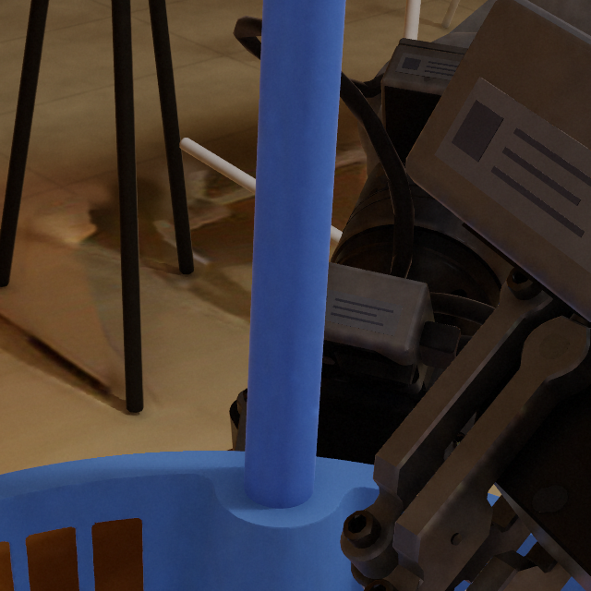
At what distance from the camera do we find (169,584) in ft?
1.69

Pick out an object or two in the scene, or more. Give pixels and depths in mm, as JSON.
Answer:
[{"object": "blue tube", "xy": [308, 150], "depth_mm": 434}, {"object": "black stand", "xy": [125, 95], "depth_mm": 1535}]

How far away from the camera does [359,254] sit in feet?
2.08

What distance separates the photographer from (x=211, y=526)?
499 millimetres

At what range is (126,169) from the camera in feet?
5.11

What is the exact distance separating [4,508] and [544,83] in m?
0.33

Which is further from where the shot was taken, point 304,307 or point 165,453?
point 165,453

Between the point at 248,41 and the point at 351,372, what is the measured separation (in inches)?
6.68

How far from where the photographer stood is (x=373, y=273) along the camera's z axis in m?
0.55

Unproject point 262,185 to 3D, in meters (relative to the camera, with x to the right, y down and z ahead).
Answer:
(-0.009, -0.030, 0.443)

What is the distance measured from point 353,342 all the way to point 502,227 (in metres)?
0.35

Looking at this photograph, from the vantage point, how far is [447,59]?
620 mm

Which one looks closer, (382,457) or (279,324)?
(382,457)

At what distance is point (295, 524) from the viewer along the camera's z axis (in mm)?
484

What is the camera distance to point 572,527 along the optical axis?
234mm

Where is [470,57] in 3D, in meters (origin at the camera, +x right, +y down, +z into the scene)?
(0.022, -0.029, 0.205)

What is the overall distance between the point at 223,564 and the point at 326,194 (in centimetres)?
12.3

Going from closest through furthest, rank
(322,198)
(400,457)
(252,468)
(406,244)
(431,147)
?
(431,147)
(400,457)
(322,198)
(252,468)
(406,244)
